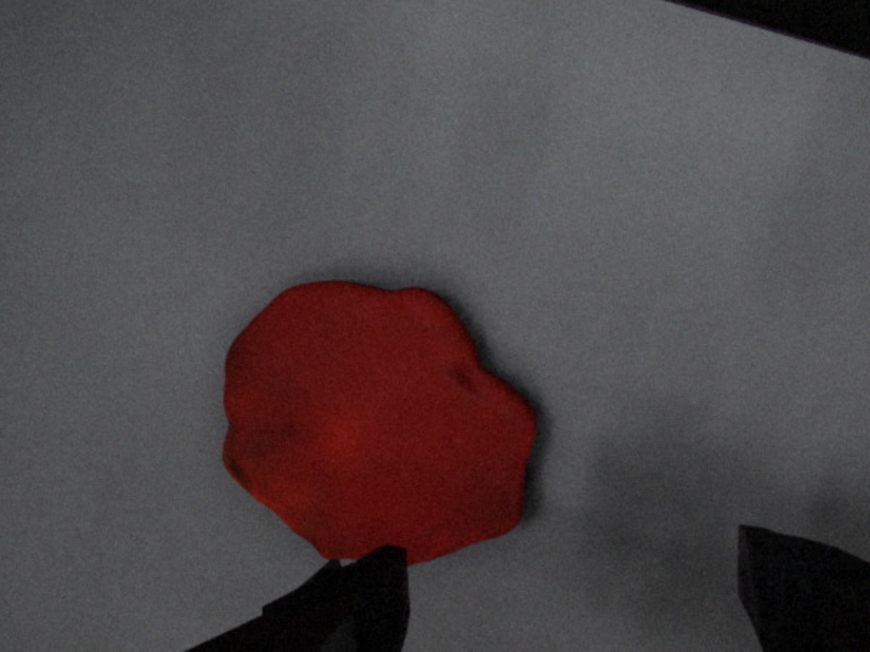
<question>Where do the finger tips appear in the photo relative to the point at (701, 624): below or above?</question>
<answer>above</answer>
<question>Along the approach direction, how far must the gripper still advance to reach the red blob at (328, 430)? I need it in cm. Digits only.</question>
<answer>6.2</answer>
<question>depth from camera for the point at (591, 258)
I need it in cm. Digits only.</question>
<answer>18.4</answer>
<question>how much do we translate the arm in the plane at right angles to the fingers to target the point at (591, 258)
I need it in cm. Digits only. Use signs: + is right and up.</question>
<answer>[+0.8, +3.5]</answer>
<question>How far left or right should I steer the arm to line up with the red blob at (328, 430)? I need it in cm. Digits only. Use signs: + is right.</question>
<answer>-5.4</answer>
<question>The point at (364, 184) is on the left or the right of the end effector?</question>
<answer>left</answer>
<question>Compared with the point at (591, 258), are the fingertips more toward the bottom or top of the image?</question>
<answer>bottom</answer>
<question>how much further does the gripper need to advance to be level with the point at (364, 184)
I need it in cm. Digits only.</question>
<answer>7.0</answer>
